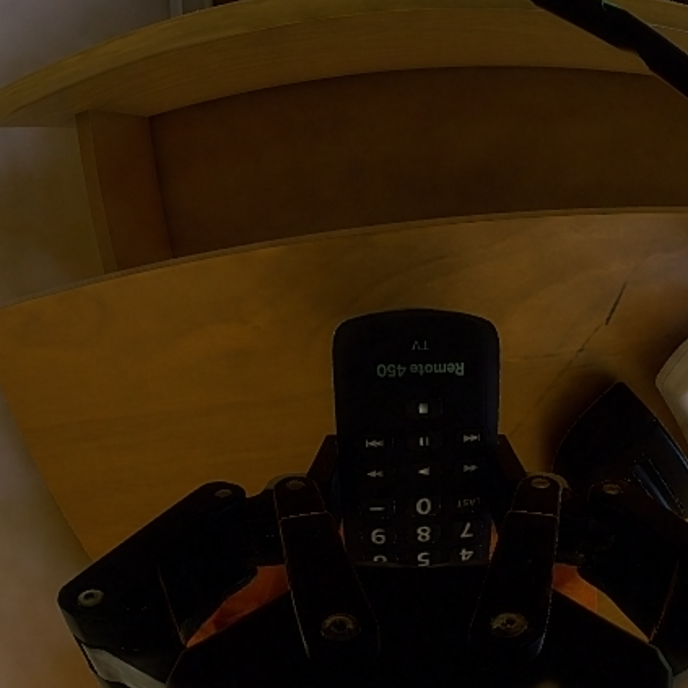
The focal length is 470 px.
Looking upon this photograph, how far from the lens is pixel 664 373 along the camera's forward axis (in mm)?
191

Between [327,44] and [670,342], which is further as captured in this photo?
[327,44]

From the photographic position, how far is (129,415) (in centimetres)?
22.4

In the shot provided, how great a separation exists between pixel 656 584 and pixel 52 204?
0.49 metres

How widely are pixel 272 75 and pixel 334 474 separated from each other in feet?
0.99

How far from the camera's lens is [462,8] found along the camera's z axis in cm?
18.8

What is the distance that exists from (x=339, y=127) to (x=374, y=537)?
334 mm

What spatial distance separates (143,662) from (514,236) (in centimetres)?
19.3

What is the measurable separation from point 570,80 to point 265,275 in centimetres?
34.3

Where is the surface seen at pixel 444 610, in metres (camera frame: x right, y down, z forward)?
(0.016, 0.047, 0.071)

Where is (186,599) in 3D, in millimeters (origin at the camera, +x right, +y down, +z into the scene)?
(-39, 60, 97)

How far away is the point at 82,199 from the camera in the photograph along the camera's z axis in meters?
0.42

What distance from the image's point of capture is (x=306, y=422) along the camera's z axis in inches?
8.78

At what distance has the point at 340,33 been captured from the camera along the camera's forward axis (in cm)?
22.3

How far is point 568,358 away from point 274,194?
285 millimetres

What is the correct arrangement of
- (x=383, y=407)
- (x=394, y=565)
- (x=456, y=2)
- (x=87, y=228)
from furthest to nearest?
(x=87, y=228) > (x=456, y=2) > (x=383, y=407) > (x=394, y=565)

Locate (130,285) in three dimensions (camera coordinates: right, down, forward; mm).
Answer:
(-97, -27, 199)

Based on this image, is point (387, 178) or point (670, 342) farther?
point (387, 178)

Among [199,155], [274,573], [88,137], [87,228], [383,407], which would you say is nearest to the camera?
[383,407]

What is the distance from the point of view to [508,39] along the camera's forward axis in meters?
0.25

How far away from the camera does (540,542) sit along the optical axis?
3.09 inches

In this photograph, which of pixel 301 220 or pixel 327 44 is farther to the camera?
pixel 301 220

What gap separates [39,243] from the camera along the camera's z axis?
0.35 metres
